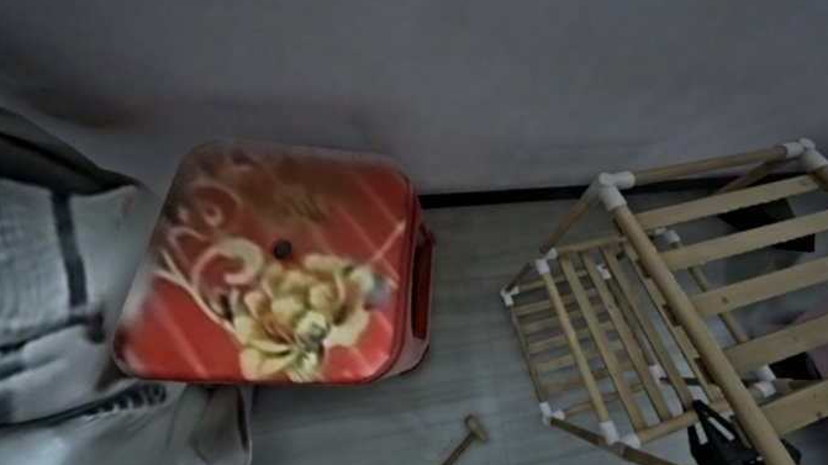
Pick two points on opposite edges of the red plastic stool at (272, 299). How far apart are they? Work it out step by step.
Actual size: about 30.0 cm
Opposite edges: (268, 384), (282, 144)
Apparent size = sqrt((282 - 268)^2 + (384 - 144)^2) = 240 px
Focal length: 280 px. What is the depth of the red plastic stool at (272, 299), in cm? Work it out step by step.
Distance from the camera = focal length * actual size / apparent size = 280 * 30.0 / 240 = 35.0 cm
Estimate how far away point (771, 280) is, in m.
0.311
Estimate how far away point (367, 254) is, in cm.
35.8
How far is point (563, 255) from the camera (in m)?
0.590
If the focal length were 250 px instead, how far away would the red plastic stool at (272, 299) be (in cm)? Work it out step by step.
Distance from the camera = focal length * actual size / apparent size = 250 * 30.0 / 240 = 31.2 cm
